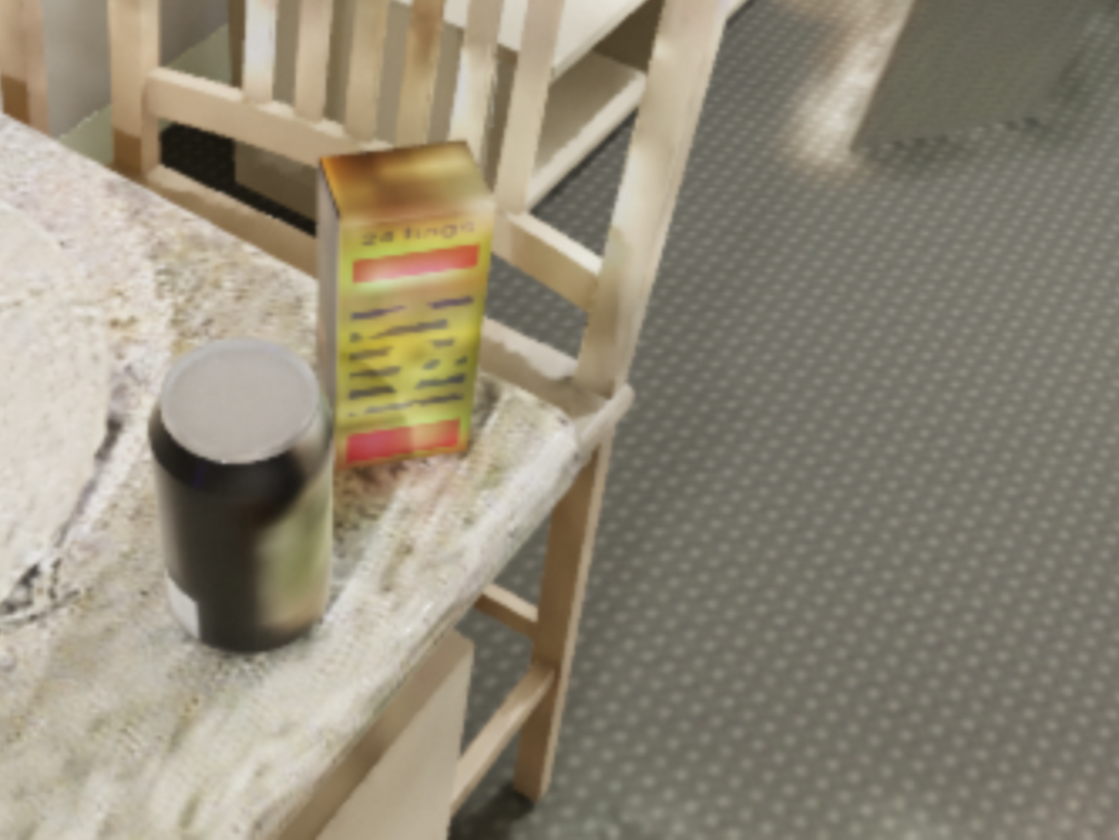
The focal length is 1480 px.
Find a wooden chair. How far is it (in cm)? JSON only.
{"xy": [690, 38], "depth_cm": 88.8}
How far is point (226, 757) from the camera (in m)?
0.552
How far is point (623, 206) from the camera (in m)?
0.980
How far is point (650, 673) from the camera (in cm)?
170.6
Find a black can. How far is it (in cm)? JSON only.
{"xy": [246, 451], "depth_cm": 49.6}
